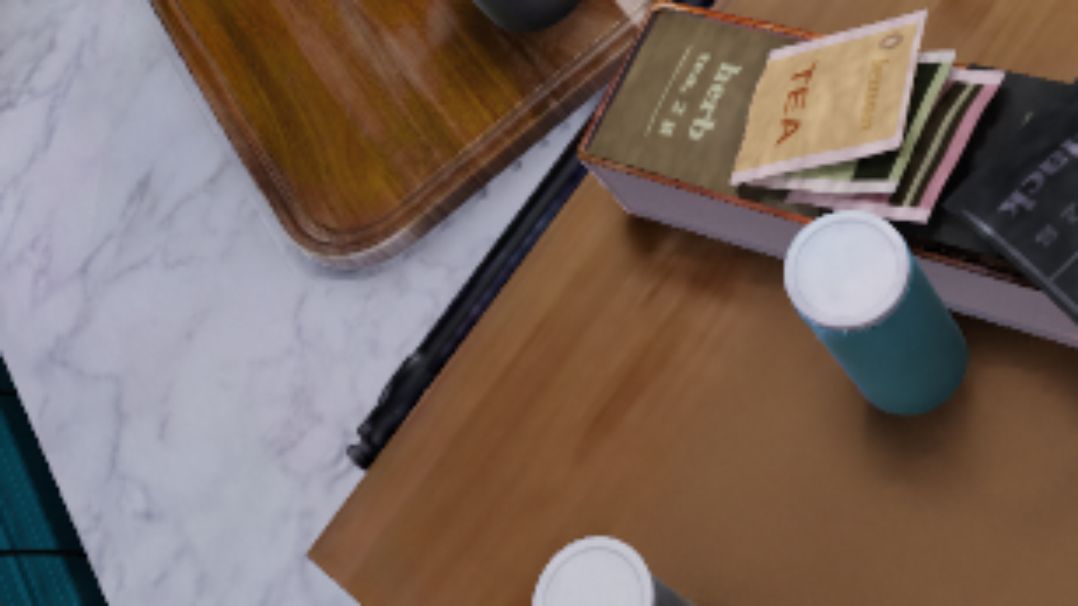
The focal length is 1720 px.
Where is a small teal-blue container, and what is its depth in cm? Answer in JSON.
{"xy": [922, 369], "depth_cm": 61.6}
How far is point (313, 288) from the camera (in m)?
0.970
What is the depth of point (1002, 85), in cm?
62.3
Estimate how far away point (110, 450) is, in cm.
97.9
